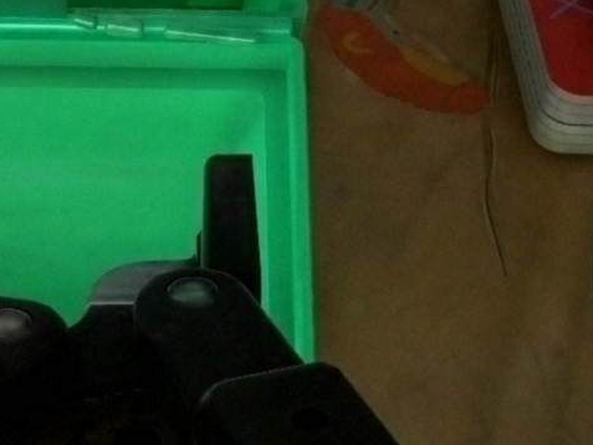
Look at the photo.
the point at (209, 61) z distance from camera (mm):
232
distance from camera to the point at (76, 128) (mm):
245
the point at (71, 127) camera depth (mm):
245
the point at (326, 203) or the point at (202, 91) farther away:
point at (326, 203)
